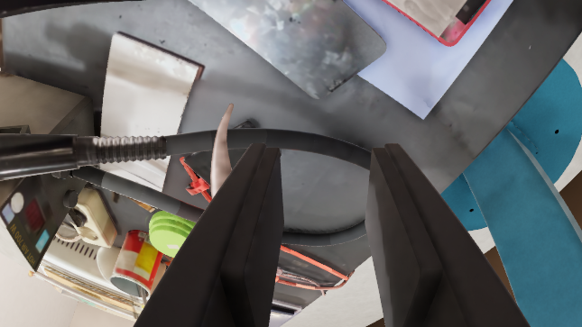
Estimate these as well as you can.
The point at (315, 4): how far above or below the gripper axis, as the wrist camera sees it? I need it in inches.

2.3 in up

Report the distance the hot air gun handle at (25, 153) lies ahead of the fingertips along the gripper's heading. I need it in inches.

approximately 2.2 in

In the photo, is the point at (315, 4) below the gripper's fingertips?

no

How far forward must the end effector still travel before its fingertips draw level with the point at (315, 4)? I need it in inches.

approximately 6.3 in

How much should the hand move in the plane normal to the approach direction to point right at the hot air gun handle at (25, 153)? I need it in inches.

7.6 in left and 0.5 in down

